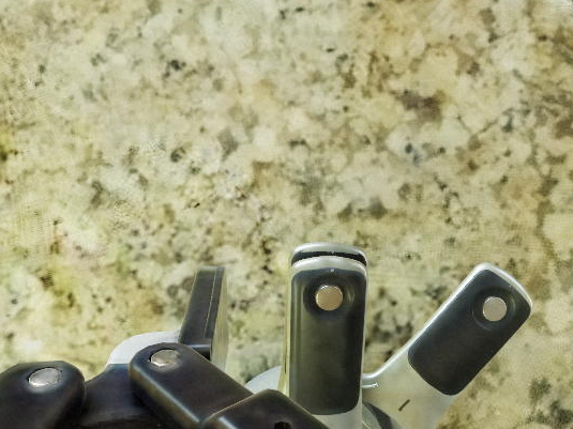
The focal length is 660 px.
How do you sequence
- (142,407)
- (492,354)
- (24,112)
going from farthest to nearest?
(24,112), (492,354), (142,407)

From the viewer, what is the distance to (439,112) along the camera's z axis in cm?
26.8

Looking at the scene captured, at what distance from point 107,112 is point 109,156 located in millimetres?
17

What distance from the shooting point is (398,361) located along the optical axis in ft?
0.75

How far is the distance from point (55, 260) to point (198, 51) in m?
0.10

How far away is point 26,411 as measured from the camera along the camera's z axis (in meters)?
0.10

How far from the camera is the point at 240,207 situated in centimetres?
26.9

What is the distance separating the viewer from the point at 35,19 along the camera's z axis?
260 mm

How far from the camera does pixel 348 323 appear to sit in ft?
0.67

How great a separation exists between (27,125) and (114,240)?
5.7cm

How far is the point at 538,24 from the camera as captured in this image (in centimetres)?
26.6

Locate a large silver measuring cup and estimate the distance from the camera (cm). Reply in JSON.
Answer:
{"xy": [423, 385], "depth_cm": 22.7}

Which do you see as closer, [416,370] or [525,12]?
[416,370]

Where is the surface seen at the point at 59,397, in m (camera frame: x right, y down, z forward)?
(-0.034, 0.028, 0.099)

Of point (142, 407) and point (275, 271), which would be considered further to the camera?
point (275, 271)

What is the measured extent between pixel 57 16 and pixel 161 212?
0.09 m

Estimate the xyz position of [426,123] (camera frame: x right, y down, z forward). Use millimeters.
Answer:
(57, -37, 268)

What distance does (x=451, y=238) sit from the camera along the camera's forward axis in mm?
272
